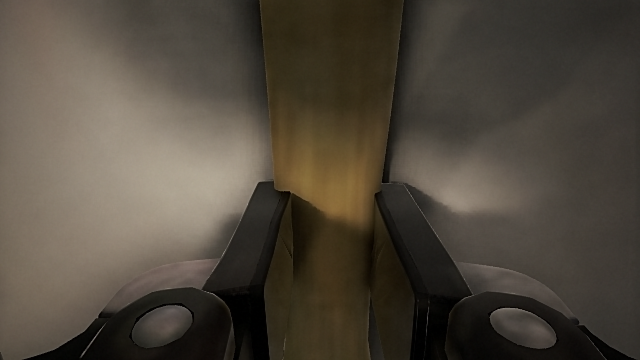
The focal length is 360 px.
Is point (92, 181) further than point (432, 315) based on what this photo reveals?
Yes

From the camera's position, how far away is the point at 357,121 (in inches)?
2.39

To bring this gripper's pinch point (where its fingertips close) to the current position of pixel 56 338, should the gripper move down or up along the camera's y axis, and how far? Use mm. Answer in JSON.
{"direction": "down", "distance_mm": 30}

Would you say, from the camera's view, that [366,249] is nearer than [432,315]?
No

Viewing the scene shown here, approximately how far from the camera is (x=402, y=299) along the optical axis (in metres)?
0.04

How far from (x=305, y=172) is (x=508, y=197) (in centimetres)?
4.5

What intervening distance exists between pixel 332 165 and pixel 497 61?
36 mm

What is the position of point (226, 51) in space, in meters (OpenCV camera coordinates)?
(-0.017, -0.023, 0.065)

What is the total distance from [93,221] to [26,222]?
0.048 ft

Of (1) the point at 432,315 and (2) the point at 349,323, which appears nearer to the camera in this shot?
(1) the point at 432,315

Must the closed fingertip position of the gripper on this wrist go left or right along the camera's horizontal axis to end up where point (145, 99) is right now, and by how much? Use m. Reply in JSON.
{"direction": "left", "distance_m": 0.036}

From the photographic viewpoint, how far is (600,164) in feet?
0.24

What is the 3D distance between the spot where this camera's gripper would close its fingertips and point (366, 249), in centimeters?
1.0

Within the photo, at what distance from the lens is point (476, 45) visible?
0.07 m

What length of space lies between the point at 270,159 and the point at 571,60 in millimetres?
60

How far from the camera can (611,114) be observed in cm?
7.0

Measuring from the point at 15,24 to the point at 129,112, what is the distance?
0.076ft

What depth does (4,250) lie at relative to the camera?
3.15 inches

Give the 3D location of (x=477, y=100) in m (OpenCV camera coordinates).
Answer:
(0.030, -0.015, 0.068)

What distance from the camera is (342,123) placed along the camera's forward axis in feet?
0.20

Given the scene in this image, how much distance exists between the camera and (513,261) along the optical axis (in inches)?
3.22

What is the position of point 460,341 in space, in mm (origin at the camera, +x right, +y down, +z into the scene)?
(12, 14, 31)

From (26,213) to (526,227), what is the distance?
109 millimetres

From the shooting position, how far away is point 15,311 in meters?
0.09

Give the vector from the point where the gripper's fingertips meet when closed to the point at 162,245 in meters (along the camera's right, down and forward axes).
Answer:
(-0.037, 0.004, 0.003)
